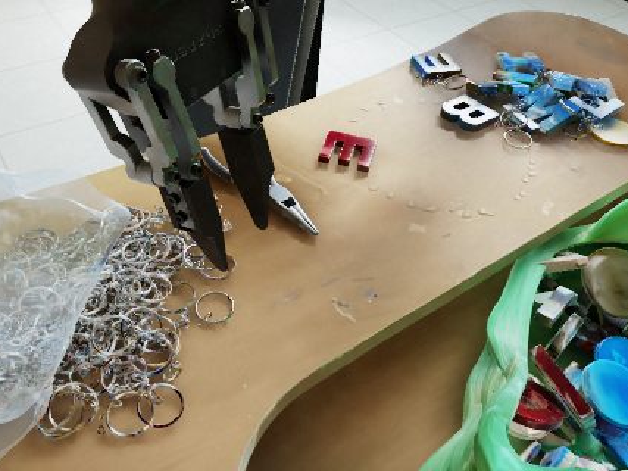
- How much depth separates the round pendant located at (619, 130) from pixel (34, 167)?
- 1043 mm
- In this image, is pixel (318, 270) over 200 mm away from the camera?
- yes
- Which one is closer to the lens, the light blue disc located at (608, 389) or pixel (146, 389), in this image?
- pixel (146, 389)
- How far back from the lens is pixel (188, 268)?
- 348 mm
